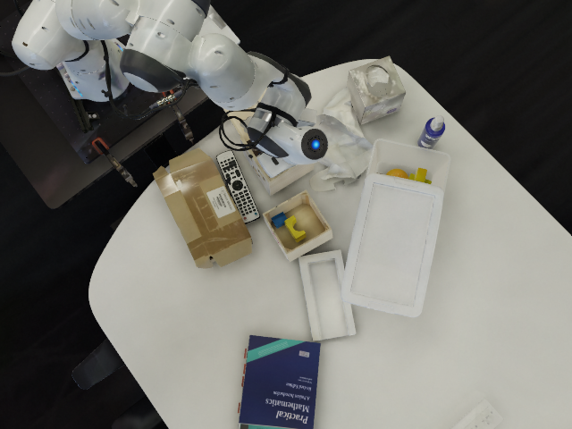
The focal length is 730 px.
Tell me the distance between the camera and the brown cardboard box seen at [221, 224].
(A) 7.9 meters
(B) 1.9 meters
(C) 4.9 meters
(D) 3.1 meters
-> B
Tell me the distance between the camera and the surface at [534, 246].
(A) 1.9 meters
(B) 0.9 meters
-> A
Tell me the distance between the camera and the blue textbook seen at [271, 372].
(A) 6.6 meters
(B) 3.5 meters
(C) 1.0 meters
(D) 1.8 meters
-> D
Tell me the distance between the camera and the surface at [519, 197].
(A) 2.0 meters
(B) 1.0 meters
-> A
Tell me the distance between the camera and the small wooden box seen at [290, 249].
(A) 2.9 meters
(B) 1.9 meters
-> B
